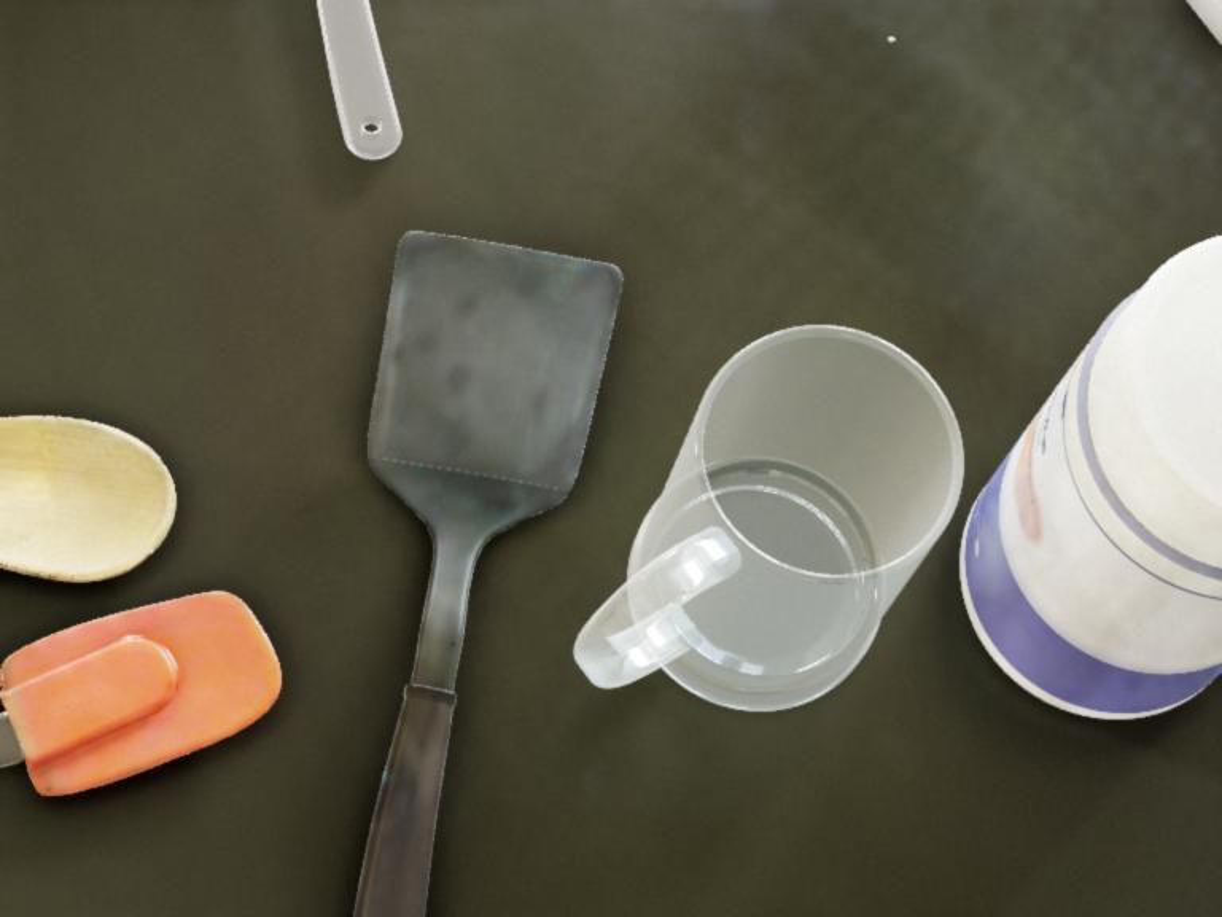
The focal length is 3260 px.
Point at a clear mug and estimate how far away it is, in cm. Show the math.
Location: (778, 489)
Edge pixels: (670, 476), (897, 595)
Size in pixels = sqrt((897 - 670)^2 + (595 - 476)^2) = 256 px
Real size ≈ 8.5 cm
Depth = focal length * real size / size in pixels = 3260 * 8.5 / 256 = 108.2 cm
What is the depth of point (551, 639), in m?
1.179
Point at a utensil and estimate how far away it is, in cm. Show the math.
Location: (365, 66)
Edge pixels: (331, 84), (386, 70)
Size in pixels = sqrt((386 - 331)^2 + (84 - 70)^2) = 57 px
Real size ≈ 2.2 cm
Depth = focal length * real size / size in pixels = 3260 * 2.2 / 57 = 125.8 cm
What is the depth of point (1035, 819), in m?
1.179
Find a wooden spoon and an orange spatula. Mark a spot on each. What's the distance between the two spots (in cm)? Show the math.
Wooden spoon: pixel (91, 524), depth ≈ 116.5 cm
Orange spatula: pixel (94, 682), depth ≈ 114.0 cm
Difference in the image plane ≈ 5.5 cm
Depth difference = 116.5 - 114.0 = 2.5 cm
Straight-line distance = sqrt(difference in the image plane^2 + depth difference^2) = sqrt(5.5^2 + 2.5^2) = 6.0 cm
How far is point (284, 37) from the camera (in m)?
1.246
